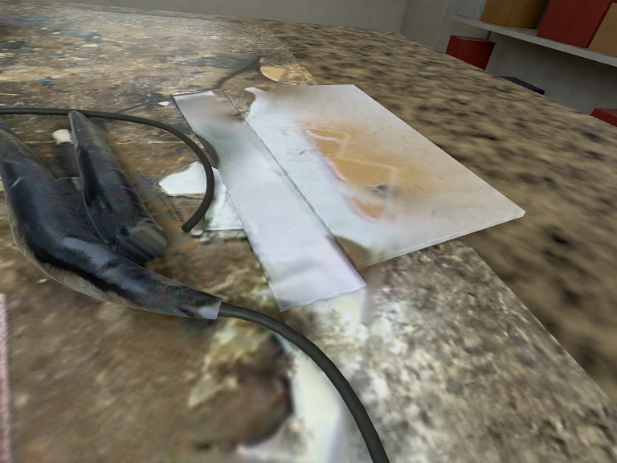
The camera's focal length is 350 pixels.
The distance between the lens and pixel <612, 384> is 183 mm.
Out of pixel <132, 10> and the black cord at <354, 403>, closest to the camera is the black cord at <354, 403>.
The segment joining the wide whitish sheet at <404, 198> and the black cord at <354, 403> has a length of 186 mm.
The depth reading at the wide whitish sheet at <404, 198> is 293 mm.
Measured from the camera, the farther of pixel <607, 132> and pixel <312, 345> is pixel <607, 132>.
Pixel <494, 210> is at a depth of 293 mm.
